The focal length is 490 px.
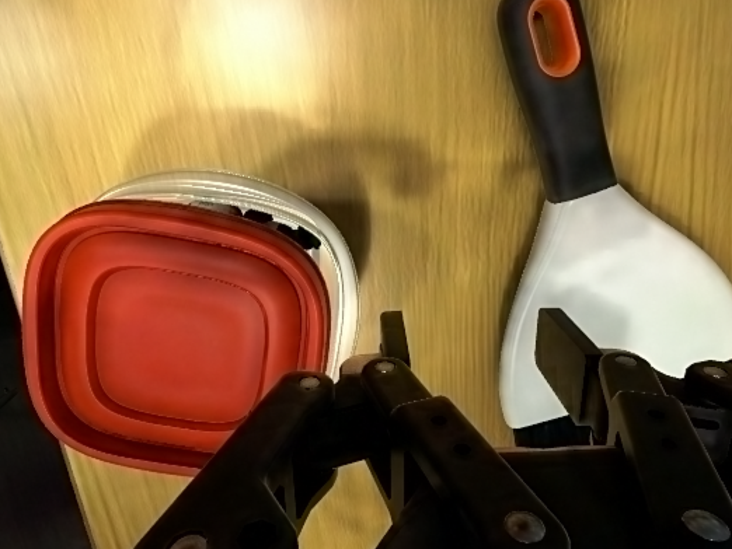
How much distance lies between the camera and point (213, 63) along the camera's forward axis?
23.7cm

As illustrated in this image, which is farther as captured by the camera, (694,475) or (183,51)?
(183,51)

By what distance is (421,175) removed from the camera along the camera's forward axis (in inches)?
10.14

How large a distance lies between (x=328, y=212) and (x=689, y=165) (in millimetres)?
199

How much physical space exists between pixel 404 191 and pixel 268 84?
0.087 meters

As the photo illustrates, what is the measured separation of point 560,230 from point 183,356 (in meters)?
0.183

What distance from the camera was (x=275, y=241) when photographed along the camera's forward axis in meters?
0.178

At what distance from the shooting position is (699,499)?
0.073 metres

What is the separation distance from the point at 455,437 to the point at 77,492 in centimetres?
31.3

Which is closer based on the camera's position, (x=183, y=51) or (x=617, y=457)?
(x=617, y=457)

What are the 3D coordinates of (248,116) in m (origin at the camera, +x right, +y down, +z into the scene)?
(-0.059, -0.079, 0.245)

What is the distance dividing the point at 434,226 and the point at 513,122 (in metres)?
0.068

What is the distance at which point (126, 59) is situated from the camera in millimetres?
235

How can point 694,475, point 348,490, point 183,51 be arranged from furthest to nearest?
point 348,490, point 183,51, point 694,475

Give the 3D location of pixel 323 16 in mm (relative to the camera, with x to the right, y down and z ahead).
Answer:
(-20, -125, 231)

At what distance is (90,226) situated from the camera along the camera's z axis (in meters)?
0.172

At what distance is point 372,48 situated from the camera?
23.7cm

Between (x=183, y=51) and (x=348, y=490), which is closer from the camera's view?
(x=183, y=51)

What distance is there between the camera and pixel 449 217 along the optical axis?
0.265 meters

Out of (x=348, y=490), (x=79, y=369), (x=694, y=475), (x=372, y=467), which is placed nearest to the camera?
(x=694, y=475)

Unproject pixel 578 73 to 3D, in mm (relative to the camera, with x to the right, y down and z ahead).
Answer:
(97, -92, 217)

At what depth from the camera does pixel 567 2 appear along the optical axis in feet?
0.690

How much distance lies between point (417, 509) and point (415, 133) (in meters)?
0.203
